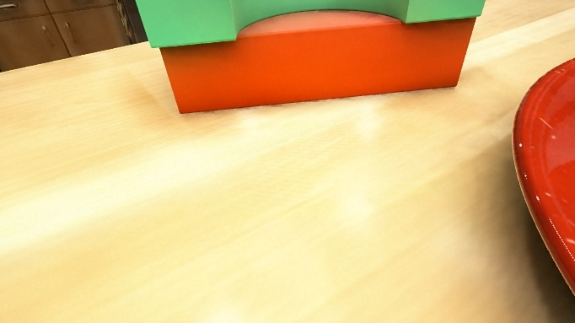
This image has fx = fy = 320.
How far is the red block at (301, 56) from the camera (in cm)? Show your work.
Real span ≈ 14.8 cm
Edges: (166, 70), (470, 40)
Apparent span = √((470 - 166)² + (70 - 40)²) = 305 px
Distance = focal length · real span / apparent span = 320 · 14.8 / 305 = 15.5 cm
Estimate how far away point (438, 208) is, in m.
0.106
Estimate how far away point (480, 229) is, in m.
0.098
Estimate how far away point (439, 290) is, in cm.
8.4
